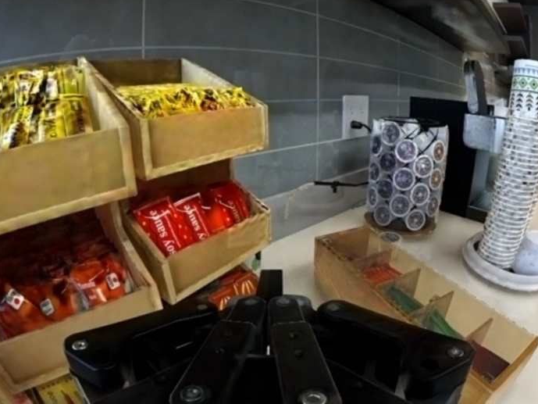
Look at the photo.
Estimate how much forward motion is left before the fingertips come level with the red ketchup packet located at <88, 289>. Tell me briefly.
Roughly 0.060 m ahead of the tips.
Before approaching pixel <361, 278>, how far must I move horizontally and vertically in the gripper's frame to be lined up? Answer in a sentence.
Move the gripper 0.110 m right and 0.087 m down.
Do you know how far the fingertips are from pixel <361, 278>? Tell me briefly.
0.252 m in a straight line.
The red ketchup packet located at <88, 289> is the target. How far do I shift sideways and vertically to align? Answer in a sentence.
Go 0.168 m left and 0.046 m down.
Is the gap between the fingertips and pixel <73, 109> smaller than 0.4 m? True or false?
True.
